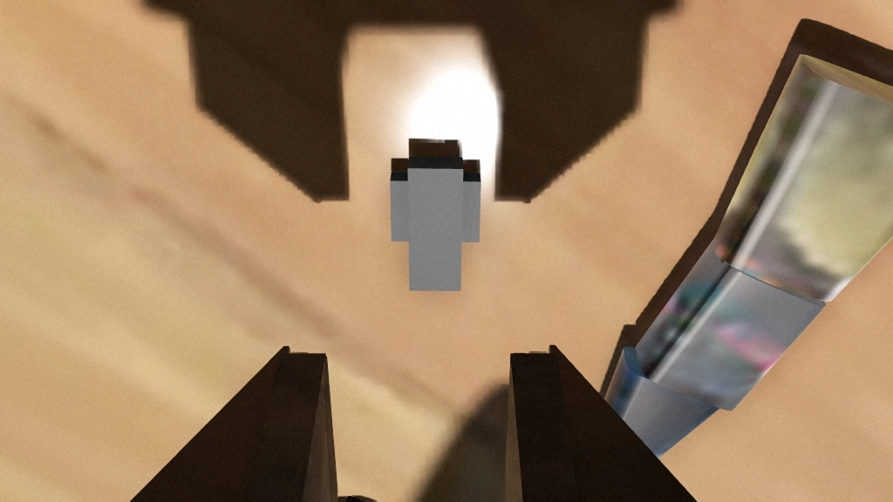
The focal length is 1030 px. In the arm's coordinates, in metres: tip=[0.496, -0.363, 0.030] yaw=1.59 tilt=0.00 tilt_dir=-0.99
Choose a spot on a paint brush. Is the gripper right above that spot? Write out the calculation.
Paint brush: at (727, 319)
Spot straight below the gripper: (425, 263)
Error right in the image ≈ 0.052 m
Error up in the image ≈ -0.007 m
Image right, in the arm's axes = (cos(yaw), sin(yaw)) = (cos(1.59), sin(1.59)) = (-0.019, 1.000)
Image up, in the arm's axes = (-sin(yaw), cos(yaw)) = (-1.000, -0.019)
Move = error right × image right + error up × image up = 0.052 × (-0.019, 1.000) + (-0.007) × (-1.000, -0.019) = (0.006, 0.052) m
New position = tip + move = (0.496, -0.363) + (0.006, 0.052) = (0.502, -0.311) m
Distance to move = √(0.006² + 0.052²) = 0.052 m
Lined up (within 0.02 m)? 0.052 ≥ 0.02, so no
